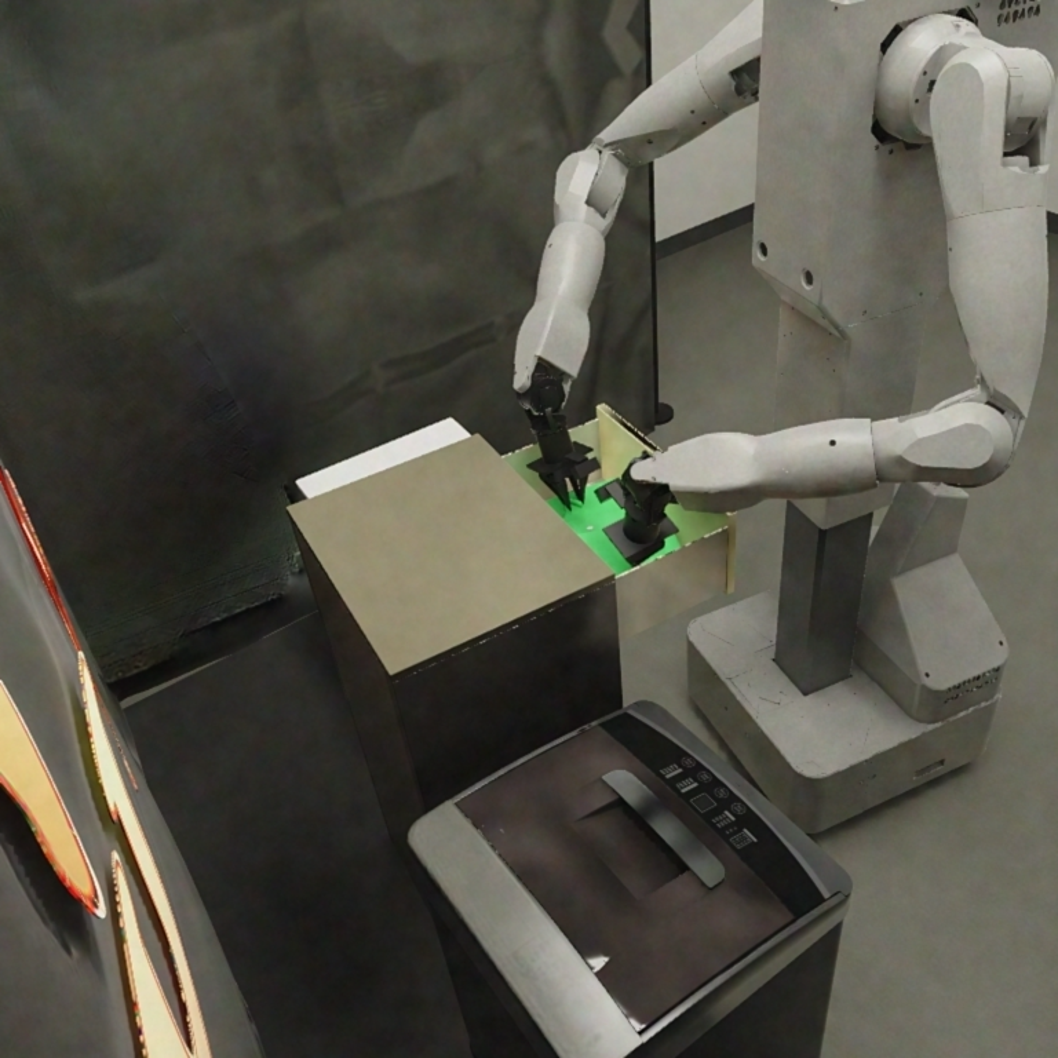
Estimate depth: the dark washing machine lid. (in m) Digits only. 1.40
What's the span of the dark washing machine lid along its longest direction? (in m) Digits only. 0.41
